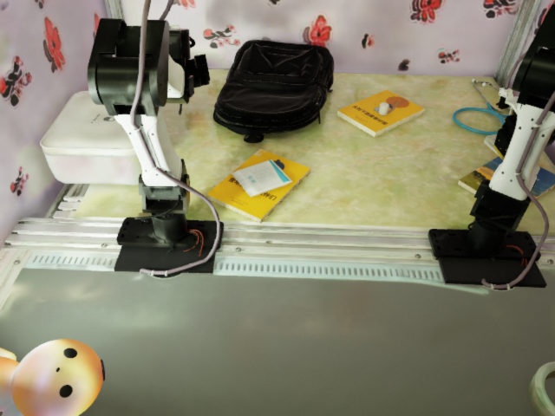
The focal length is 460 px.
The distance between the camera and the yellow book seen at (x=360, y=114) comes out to 1.261 meters.
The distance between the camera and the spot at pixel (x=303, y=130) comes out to 1.225 meters.
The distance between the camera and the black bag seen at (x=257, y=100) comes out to 1.203 meters.
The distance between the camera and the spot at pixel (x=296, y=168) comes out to 1.075 meters.
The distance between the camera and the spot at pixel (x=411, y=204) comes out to 1.008 meters.
